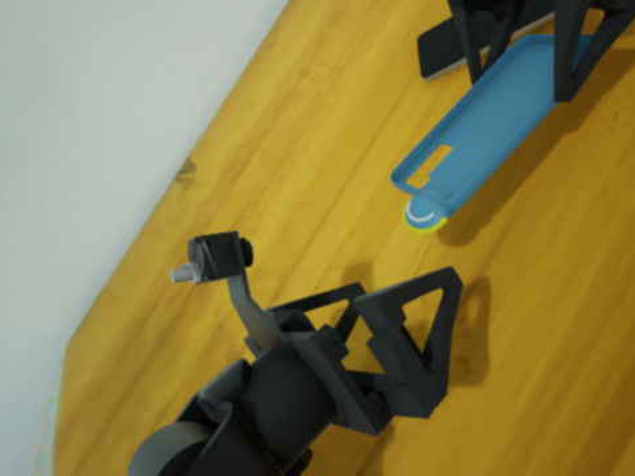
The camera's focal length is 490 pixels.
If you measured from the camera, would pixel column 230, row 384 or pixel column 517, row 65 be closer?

pixel column 230, row 384

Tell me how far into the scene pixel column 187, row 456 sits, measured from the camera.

Maybe 22.9 cm.

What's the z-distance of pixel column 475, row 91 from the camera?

It's roughly 40.1 cm from the lens.

